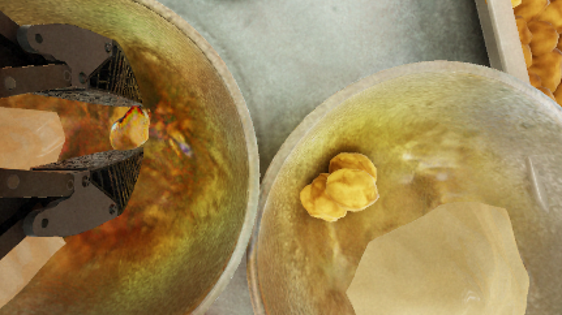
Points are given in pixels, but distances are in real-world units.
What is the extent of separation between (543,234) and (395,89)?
5.23 inches

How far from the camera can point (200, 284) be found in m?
0.175

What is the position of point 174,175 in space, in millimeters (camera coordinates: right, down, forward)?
(-78, 11, 225)

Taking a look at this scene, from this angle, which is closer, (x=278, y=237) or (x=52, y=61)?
(x=52, y=61)

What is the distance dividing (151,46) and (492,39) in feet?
0.753

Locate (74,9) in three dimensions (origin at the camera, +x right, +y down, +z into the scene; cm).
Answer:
(-11.3, -8.1, 15.7)

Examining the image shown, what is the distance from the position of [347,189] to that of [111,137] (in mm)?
145

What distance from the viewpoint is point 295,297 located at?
0.223m

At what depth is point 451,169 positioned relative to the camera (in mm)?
252

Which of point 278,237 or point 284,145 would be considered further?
point 278,237

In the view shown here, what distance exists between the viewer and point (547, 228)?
22.8 cm

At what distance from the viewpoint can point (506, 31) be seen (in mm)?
207

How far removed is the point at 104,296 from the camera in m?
0.196

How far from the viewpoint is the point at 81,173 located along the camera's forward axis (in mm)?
116

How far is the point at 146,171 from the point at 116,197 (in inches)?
3.09

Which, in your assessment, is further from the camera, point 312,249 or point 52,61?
point 312,249

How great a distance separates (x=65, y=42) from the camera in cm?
10.4

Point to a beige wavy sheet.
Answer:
[433,262]
